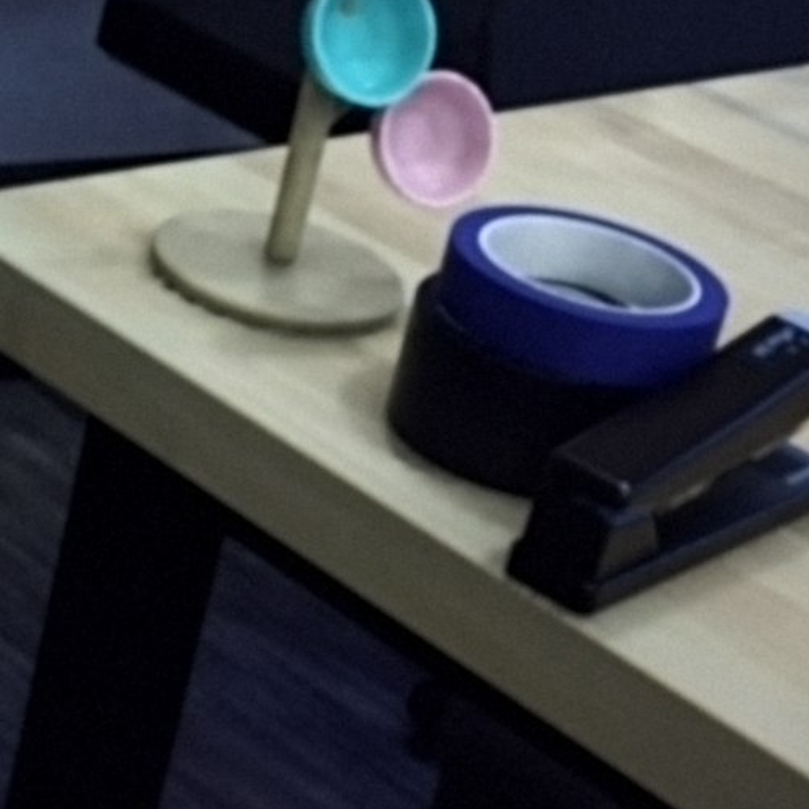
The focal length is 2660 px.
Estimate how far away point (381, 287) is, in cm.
105.7
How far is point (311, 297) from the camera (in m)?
1.035
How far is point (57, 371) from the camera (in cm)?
102.2
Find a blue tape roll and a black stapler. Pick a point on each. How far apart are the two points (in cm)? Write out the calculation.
Blue tape roll: at (508, 232), depth ≈ 97.2 cm
Black stapler: at (727, 471), depth ≈ 91.4 cm
Gap across the image ≈ 10.5 cm
Depth gap = 97.2 - 91.4 = 5.8 cm
Straight-line distance = √(gap across the image² + depth gap²) = √(10.5² + 5.8²) = 12.0 cm
